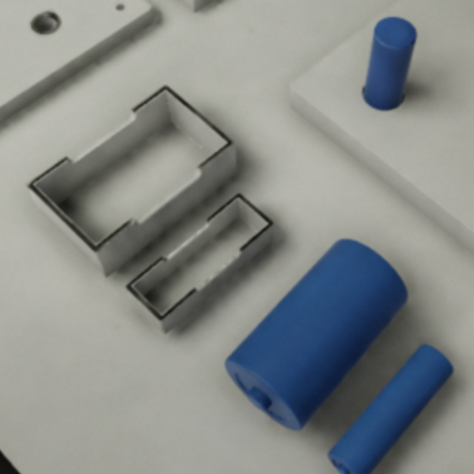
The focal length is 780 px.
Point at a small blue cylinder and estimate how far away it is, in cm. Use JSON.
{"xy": [353, 451], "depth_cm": 24.5}
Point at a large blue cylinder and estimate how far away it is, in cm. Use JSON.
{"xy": [306, 318], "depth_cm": 24.7}
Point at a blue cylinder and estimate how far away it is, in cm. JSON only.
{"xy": [389, 67], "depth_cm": 29.3}
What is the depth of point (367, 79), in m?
0.308
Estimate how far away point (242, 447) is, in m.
0.257
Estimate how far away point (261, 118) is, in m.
0.325
